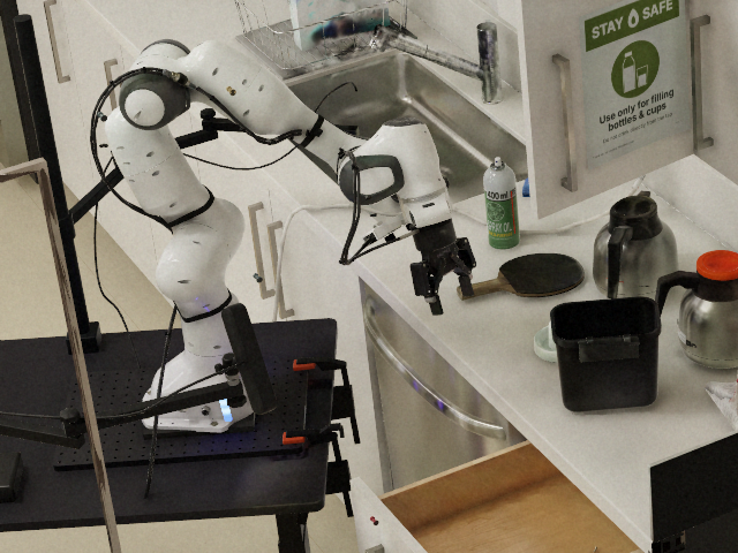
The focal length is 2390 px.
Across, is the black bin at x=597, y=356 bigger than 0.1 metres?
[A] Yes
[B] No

A

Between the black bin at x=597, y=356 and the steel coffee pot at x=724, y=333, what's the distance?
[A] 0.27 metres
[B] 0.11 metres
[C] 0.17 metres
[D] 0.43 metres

A

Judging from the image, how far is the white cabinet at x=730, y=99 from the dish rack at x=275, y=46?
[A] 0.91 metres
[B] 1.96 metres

B

